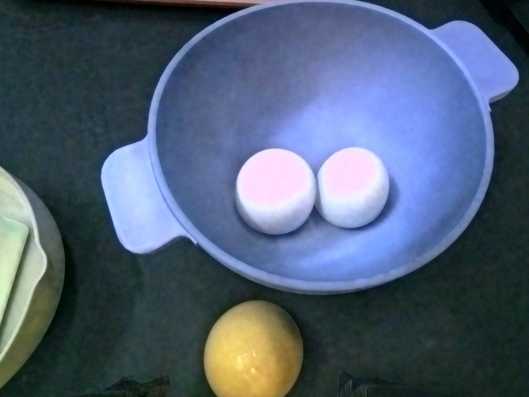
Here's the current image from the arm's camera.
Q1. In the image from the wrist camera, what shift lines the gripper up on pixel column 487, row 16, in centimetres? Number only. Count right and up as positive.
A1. (14.9, 20.2)

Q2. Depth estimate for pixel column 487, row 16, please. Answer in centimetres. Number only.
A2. 18.7

